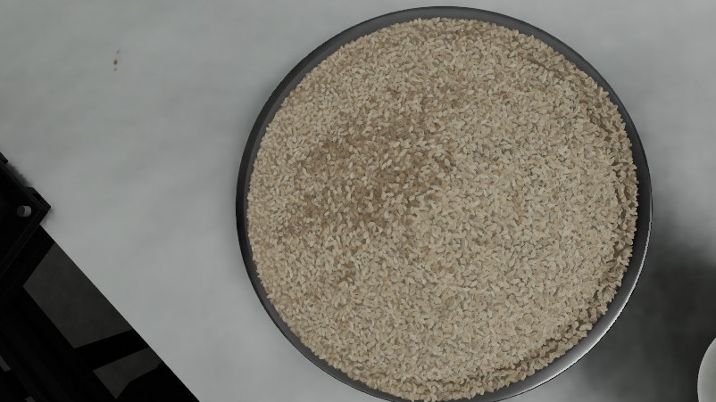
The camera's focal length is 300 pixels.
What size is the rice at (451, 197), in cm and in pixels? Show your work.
Real span ≈ 21.5 cm
Edges: (321, 359), (565, 58)
Span in the image = √((565 - 321)² + (359 - 58)²) = 387 px
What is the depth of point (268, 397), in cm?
21.6
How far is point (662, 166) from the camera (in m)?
0.185
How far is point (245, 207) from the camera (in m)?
0.192
